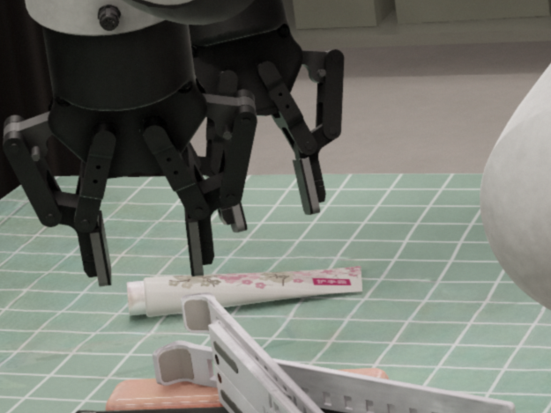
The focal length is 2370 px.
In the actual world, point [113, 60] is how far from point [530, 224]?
about 0.32 meters
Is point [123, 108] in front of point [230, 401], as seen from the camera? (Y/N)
Y
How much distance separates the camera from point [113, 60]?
about 1.19 meters
